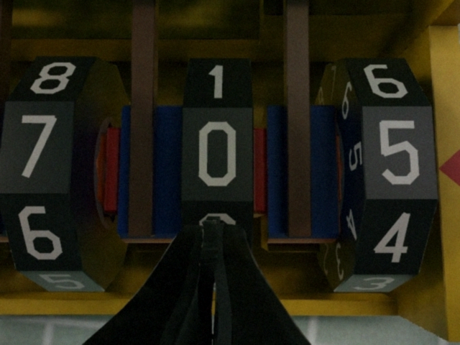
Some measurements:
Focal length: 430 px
Work out how far the gripper fingertips are from the dial seen at (208, 111).
A) 1.6 cm B) 3.3 cm C) 0.7 cm
B

fingers to the brown forked bar seen at (142, 206) how far
A) 5.0 cm B) 3.0 cm
B

Need to know: does aligning with the spot at pixel (42, 336) require a leftward move of the jaws?
A) Yes B) No
A

Distance from the end of the fingers to the spot at pixel (124, 231), please.
A) 3.7 cm B) 2.5 cm
A

How big is the sideways gap from the hand to the spot at pixel (144, 214), and which way? Use cm.
Left 1.7 cm.

